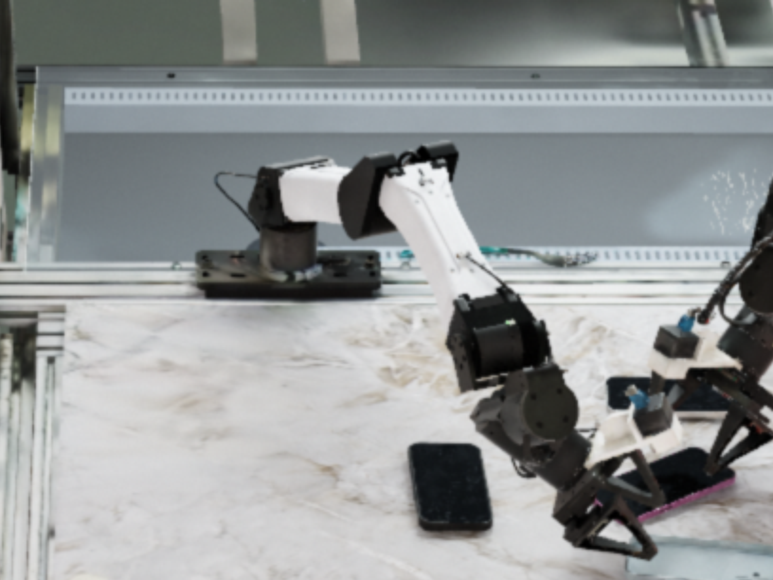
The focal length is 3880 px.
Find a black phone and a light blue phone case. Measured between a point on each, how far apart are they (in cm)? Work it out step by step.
Black phone: at (438, 472), depth ≈ 386.5 cm
Light blue phone case: at (698, 567), depth ≈ 375.0 cm
Difference in the image plane ≈ 26.5 cm
Depth difference = 386.5 - 375.0 = 11.5 cm
Straight-line distance = √(difference in the image plane² + depth difference²) = √(26.5² + 11.5²) = 28.9 cm
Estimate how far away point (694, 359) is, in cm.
378.6
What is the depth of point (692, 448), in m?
3.918
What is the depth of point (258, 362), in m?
4.057
